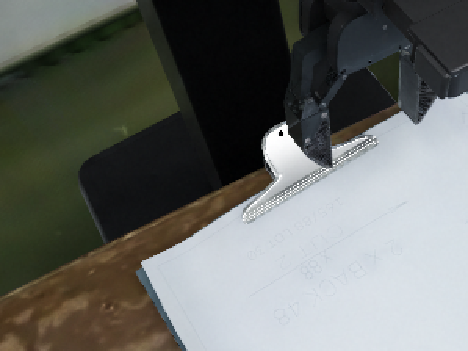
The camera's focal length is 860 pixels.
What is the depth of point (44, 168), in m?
1.98
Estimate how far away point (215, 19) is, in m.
1.04
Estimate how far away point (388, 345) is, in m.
0.70
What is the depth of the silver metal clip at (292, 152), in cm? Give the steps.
Physical size ≈ 6.4 cm
Opposite edges: (276, 125), (312, 184)
Apparent size = √((312 − 276)² + (184 − 125)²) = 69 px
Distance = focal length × physical size ÷ apparent size = 860 × 6.4 ÷ 69 = 79.8 cm
